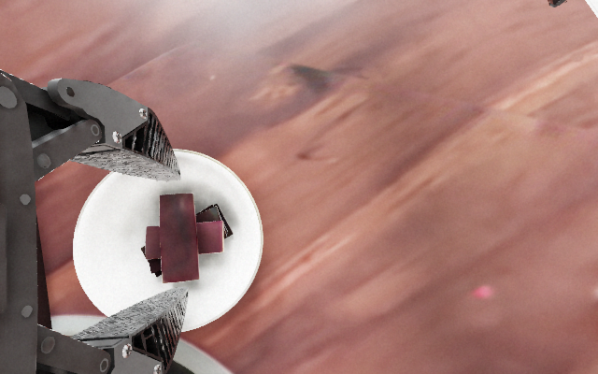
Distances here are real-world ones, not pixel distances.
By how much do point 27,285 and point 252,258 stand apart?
0.132 meters

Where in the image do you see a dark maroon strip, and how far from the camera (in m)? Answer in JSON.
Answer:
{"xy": [173, 222], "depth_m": 0.209}

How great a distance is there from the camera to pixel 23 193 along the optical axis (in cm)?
6.7

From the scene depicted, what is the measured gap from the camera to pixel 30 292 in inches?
2.62

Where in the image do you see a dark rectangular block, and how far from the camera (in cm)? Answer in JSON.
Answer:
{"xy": [210, 215], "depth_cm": 21.6}

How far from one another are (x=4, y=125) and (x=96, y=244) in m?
0.148

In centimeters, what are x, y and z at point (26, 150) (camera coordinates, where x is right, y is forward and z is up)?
(-6.1, 6.9, 0.8)

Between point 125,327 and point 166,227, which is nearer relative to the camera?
point 125,327

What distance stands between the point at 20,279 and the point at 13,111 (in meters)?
0.036

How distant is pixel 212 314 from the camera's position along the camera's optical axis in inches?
7.30

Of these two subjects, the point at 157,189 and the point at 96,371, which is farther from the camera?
the point at 157,189

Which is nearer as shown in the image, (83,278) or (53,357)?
(53,357)

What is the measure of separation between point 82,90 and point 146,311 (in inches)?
3.90

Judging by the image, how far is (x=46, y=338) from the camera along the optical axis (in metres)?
0.083

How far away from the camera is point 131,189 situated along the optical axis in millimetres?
202

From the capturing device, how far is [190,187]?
22.4 cm

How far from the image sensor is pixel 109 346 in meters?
0.109

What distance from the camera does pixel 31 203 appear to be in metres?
0.069

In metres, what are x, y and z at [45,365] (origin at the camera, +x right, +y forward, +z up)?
(-0.068, 0.083, -0.048)
